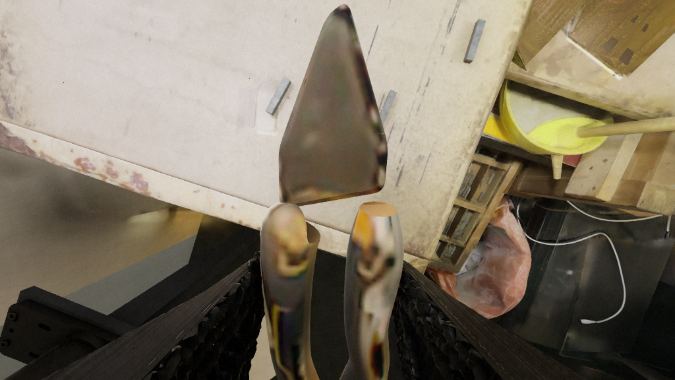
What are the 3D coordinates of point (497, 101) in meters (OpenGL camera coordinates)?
(0.234, 0.130, -0.325)

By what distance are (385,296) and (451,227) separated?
0.507 m

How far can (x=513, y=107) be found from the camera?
0.982 feet

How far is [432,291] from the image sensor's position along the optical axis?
0.065 m

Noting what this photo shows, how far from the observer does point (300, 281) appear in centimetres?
7.7

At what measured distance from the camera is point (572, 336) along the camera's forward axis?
55.0 cm

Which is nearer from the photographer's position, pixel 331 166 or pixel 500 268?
pixel 331 166

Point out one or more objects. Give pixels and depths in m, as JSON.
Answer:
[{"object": "grey metal bar", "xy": [470, 45], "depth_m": 0.131}]

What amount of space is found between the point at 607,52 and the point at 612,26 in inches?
0.92

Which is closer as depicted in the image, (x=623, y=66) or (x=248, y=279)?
(x=248, y=279)

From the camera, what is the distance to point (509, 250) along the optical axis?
0.568 meters

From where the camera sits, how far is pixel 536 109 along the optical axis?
298 mm

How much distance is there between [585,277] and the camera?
53.7 cm

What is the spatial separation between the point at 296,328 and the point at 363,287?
0.106ft

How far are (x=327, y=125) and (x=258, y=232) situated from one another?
0.759 meters

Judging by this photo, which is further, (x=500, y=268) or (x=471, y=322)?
(x=500, y=268)

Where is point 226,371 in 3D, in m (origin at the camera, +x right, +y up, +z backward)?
(-0.034, -0.056, -0.069)

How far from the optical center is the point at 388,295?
7.6 centimetres
